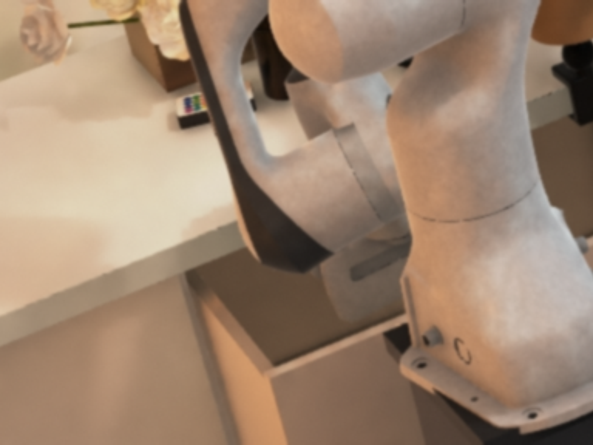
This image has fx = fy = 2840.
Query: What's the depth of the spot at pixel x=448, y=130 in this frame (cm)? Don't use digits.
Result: two hundred nineteen centimetres
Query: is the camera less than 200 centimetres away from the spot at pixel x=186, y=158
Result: no
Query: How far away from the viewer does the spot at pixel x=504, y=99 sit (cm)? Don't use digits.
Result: two hundred nineteen centimetres
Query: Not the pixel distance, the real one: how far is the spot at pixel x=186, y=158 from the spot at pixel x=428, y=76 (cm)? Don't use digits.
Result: fifty-eight centimetres
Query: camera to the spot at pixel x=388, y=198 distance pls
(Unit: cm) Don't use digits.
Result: two hundred forty-three centimetres
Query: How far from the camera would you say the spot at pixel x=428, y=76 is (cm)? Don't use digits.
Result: two hundred twenty-one centimetres
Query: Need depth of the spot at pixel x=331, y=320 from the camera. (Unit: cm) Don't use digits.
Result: two hundred ninety-five centimetres
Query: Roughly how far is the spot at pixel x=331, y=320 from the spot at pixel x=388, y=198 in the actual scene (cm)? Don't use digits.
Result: fifty-three centimetres
